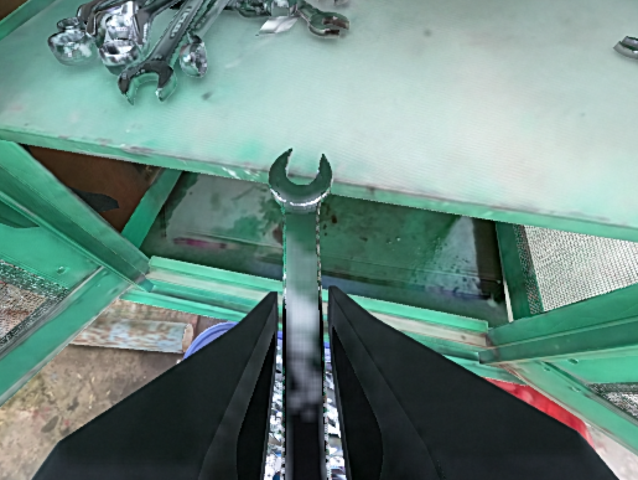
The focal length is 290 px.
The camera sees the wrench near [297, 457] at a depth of 0.093 m.
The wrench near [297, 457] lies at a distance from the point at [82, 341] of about 0.566 m.
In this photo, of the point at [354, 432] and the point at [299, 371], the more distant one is the point at [299, 371].
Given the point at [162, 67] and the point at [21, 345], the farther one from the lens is the point at [21, 345].
